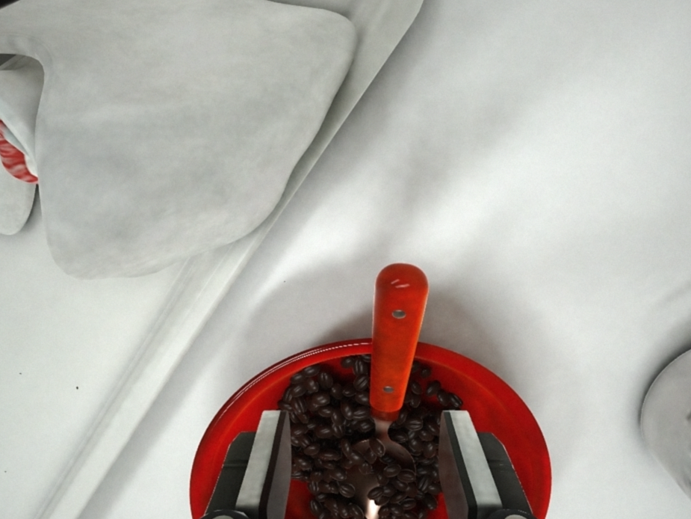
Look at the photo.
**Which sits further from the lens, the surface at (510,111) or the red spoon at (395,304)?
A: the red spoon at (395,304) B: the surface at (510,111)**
B

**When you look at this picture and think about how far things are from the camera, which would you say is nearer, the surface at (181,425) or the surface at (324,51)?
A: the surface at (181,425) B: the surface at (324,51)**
B

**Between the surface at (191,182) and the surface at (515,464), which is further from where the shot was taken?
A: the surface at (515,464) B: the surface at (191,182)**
A

